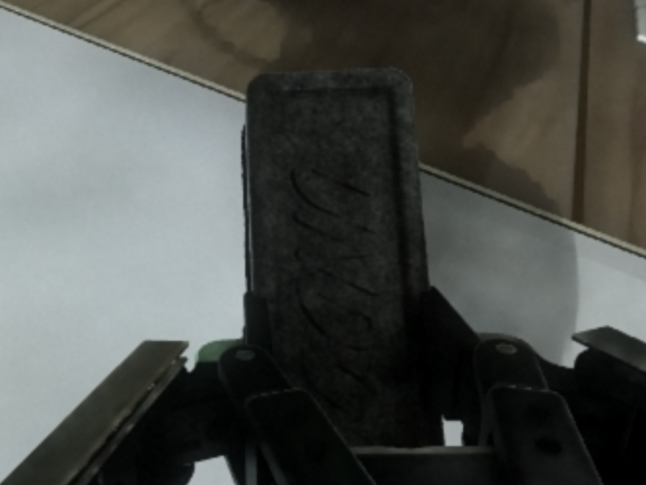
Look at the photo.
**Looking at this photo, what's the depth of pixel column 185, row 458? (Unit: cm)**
In this image, the depth of pixel column 185, row 458 is roughly 11.4 cm.

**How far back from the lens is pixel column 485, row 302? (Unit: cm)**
Relative to the camera, pixel column 485, row 302 sits at a depth of 37.7 cm.

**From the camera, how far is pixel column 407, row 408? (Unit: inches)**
In camera coordinates, pixel column 407, row 408 has a depth of 6.1 in.

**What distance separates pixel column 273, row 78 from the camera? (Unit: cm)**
The distance between the lens and pixel column 273, row 78 is 17.6 cm.

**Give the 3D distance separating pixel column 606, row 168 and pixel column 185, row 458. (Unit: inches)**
Measured point to point, pixel column 606, row 168 and pixel column 185, row 458 are 19.5 in apart.

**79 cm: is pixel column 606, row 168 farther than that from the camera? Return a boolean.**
False

